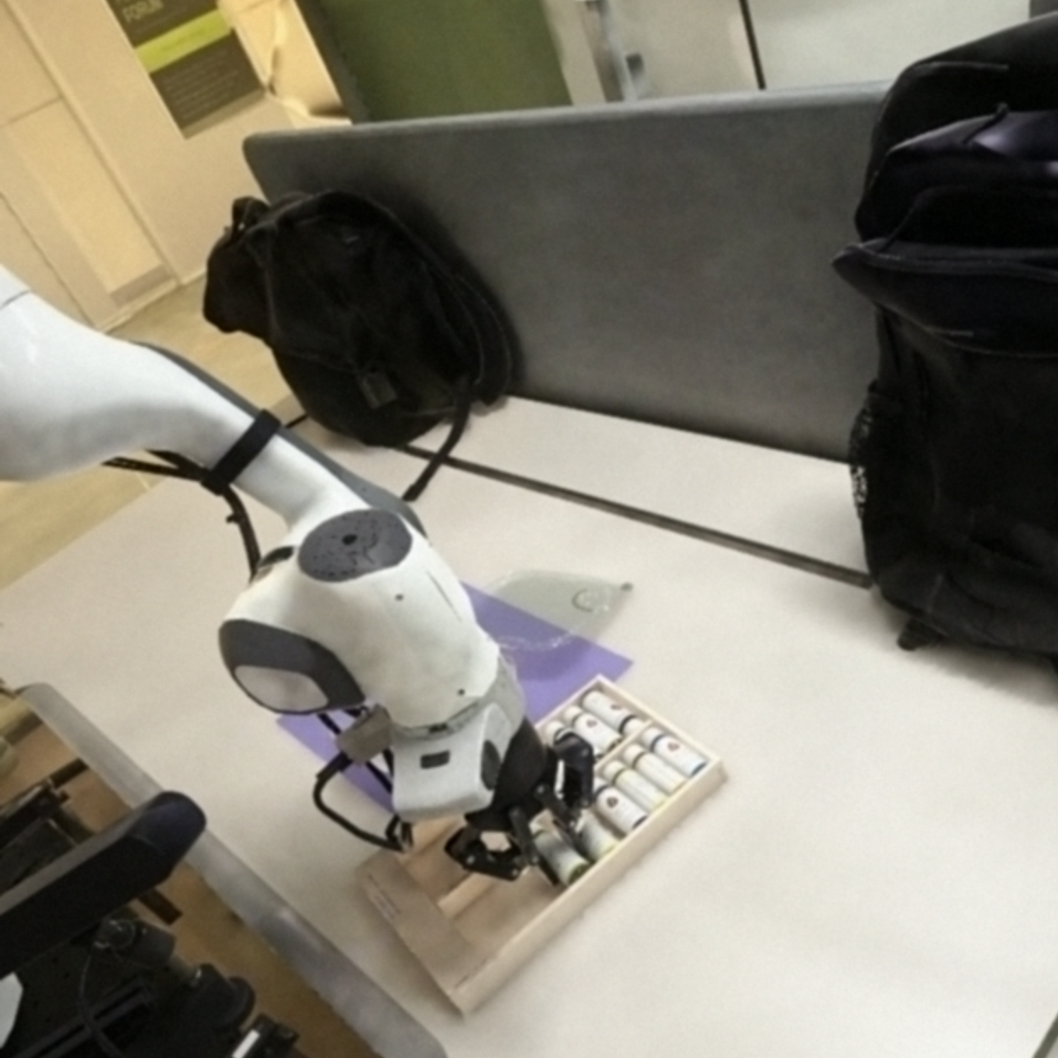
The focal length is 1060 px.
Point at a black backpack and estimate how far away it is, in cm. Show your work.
Position in the image: (380, 372)
Edges: (225, 227), (465, 422)
Apparent size = √((465 − 225)² + (422 − 227)²) = 309 px
True size ≈ 44.2 cm
Distance from the camera = focal length × true size ÷ apparent size = 1060 × 44.2 ÷ 309 = 151.6 cm
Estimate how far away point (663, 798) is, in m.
0.880
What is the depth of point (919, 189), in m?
0.736
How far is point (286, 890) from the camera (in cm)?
96.9
